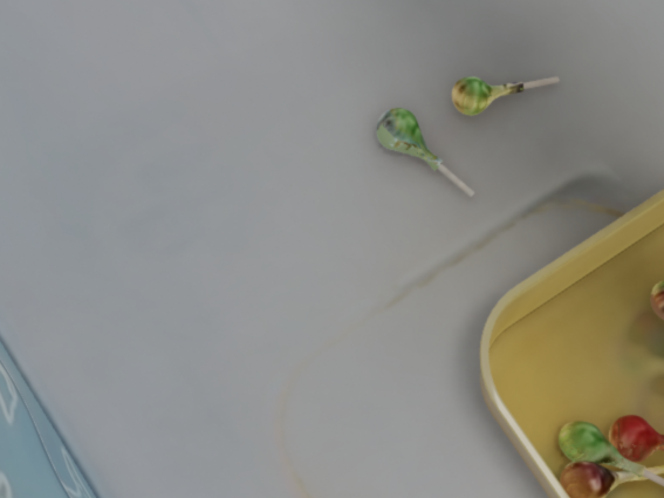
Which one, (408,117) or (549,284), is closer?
(549,284)

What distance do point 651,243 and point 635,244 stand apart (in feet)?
0.04

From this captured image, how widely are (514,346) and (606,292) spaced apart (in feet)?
0.24

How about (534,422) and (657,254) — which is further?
(657,254)

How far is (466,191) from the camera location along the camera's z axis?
1.802 ft

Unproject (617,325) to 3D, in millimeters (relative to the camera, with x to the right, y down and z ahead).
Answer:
(185, 49, 526)

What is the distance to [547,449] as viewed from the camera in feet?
1.64

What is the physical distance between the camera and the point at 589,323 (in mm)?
526

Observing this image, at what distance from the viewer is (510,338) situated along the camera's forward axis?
52.0 cm

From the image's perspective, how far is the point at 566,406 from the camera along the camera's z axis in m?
0.51

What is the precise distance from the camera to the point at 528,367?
515 mm

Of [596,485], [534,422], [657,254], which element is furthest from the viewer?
[657,254]

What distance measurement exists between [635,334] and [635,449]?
79 millimetres

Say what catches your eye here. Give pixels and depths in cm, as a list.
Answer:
- dark red lollipop (590, 484): 46.8 cm
- green lollipop (398, 135): 54.1 cm

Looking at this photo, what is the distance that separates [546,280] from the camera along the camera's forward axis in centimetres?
47.8

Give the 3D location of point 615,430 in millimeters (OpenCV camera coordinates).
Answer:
(170, 109, 489)

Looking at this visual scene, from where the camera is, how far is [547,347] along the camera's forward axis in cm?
52.0
